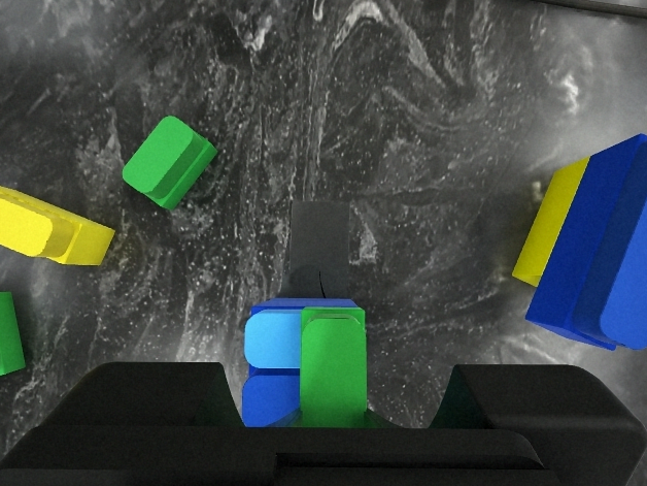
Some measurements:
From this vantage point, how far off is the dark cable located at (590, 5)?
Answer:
28.0 cm or so.
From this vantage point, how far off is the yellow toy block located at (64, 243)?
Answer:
23.2 cm or so.
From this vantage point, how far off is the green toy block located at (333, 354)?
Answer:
14.1 cm or so.
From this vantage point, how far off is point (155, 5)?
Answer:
29.4 cm or so.
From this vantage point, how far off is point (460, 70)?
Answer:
28.4 cm or so.
